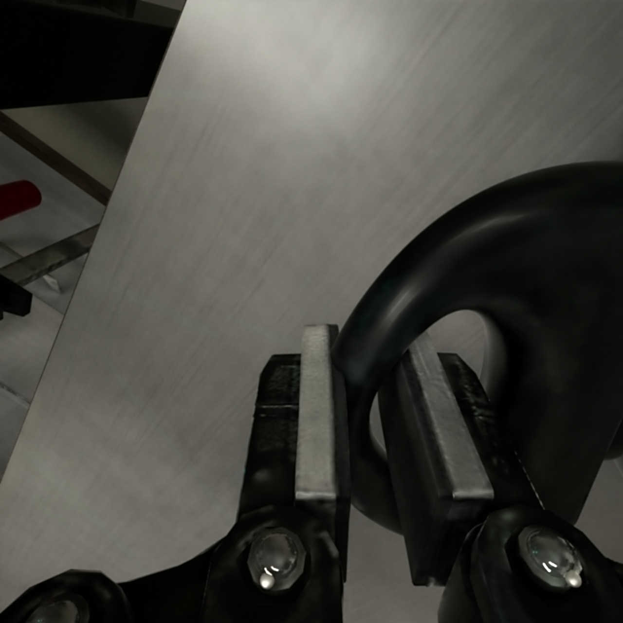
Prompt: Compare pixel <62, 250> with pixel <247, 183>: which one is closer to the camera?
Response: Pixel <247, 183>

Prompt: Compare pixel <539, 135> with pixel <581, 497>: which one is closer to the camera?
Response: Pixel <581, 497>

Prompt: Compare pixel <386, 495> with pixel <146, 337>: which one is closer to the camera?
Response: Pixel <386, 495>

